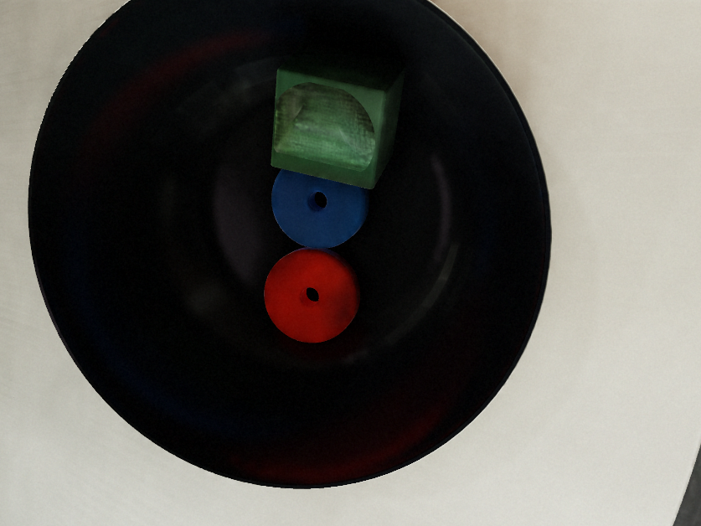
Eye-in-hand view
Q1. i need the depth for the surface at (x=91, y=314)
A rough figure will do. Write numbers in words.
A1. thirteen inches

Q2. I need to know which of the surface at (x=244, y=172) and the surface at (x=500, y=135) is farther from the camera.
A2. the surface at (x=244, y=172)

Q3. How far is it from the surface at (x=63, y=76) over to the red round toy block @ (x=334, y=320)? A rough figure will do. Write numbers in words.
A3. five inches

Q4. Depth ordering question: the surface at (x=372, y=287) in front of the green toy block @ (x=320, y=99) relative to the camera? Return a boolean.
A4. false

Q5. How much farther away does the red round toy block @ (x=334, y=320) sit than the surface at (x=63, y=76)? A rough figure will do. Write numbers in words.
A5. two inches

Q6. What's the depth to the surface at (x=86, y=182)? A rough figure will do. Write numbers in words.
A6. thirteen inches

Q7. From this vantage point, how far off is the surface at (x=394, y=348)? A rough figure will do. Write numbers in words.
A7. fourteen inches

